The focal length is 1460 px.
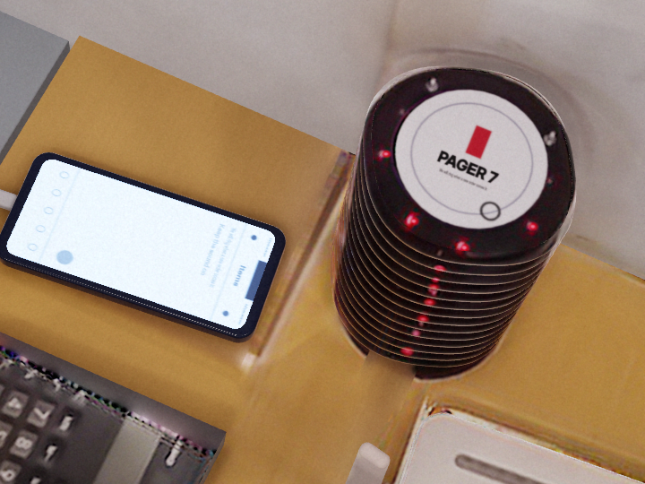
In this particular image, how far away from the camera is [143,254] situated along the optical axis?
831mm

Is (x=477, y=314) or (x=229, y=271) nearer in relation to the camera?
(x=477, y=314)

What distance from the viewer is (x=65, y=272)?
823 millimetres

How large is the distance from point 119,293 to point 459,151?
23.9cm

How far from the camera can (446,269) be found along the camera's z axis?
676 millimetres

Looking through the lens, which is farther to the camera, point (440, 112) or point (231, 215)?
point (231, 215)

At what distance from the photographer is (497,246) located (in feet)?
2.17

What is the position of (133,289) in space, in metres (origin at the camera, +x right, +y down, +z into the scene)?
(-0.106, 0.026, 0.823)

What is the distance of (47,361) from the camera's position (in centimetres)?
78.8

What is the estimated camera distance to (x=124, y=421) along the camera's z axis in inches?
30.56

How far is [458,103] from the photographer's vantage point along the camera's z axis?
688 mm

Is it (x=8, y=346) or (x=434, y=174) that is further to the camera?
(x=8, y=346)

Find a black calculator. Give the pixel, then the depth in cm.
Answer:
(28, 453), 76.6 cm

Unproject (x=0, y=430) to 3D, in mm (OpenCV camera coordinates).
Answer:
(-169, 99, 770)

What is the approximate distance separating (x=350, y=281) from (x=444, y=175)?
0.412ft

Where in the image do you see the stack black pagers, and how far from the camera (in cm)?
(511, 151), 68.0 cm

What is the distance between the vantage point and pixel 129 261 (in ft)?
2.72

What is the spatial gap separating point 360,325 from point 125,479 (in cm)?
15.4

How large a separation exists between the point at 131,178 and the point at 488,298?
24.4cm

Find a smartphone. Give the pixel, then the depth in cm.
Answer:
[154,232], 83.7 cm
